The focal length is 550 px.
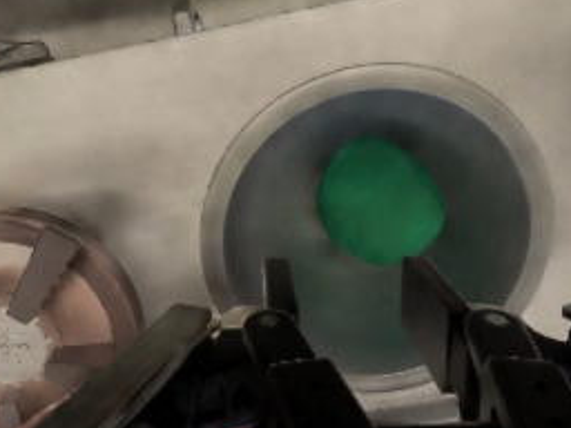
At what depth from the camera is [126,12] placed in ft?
2.021

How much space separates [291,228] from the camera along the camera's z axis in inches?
12.69

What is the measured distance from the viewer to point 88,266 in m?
0.246

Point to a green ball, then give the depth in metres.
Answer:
(360, 186), 0.267 metres

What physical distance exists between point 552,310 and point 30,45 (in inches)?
11.54

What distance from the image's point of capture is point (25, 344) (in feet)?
0.833

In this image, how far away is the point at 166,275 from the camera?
0.264 meters

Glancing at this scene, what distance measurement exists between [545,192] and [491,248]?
0.045 m

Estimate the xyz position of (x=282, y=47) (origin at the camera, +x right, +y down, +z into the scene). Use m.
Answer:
(-0.003, -0.072, 0.232)

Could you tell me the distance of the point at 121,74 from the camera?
22.9 centimetres

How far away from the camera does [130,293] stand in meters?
0.258

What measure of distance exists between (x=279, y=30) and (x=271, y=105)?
0.107ft

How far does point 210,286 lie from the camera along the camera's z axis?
26.7cm

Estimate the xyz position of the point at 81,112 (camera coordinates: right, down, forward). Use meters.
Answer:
(-0.092, -0.045, 0.233)
